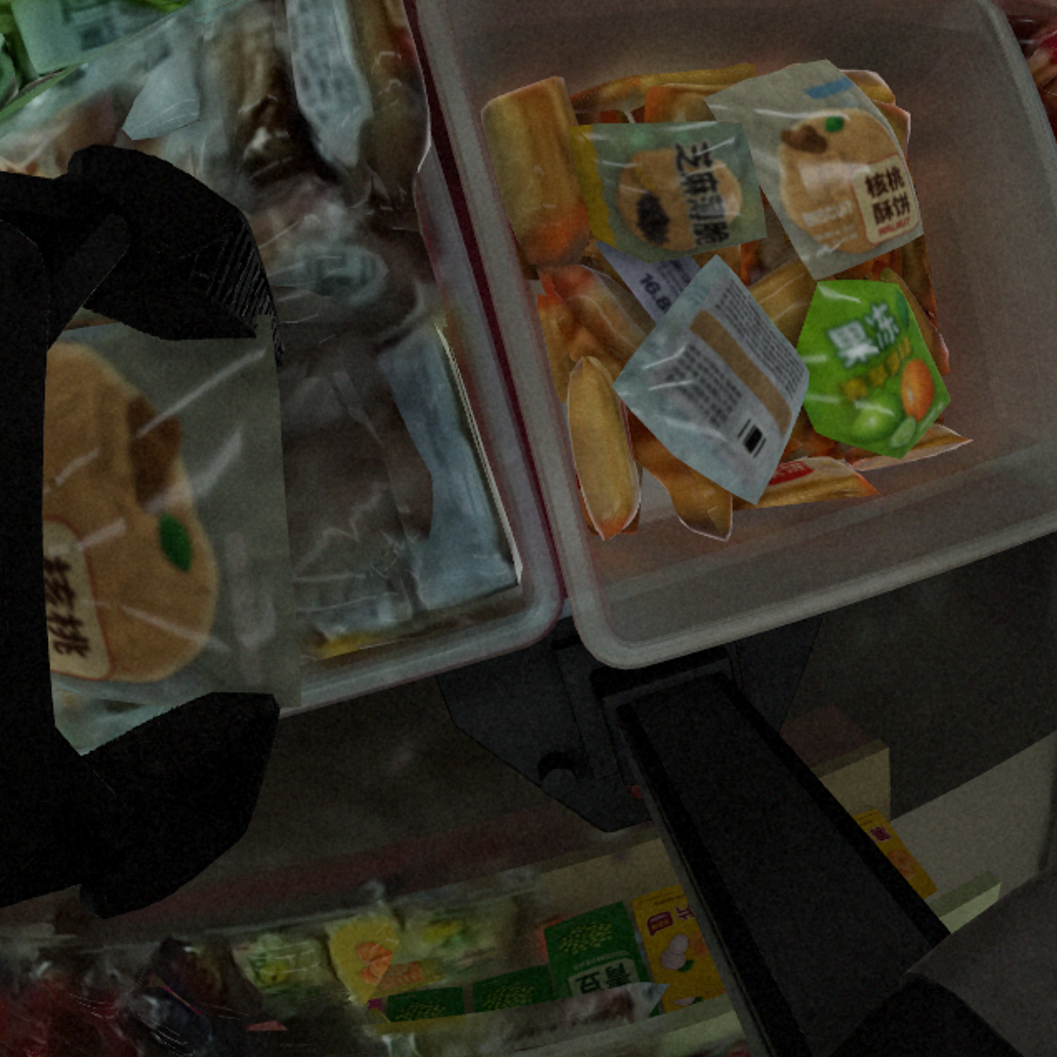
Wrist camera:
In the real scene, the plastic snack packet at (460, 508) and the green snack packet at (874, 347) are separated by 9 inches, point to point.
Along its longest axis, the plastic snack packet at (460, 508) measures 4 inches.
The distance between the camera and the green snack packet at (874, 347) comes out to 12 inches.
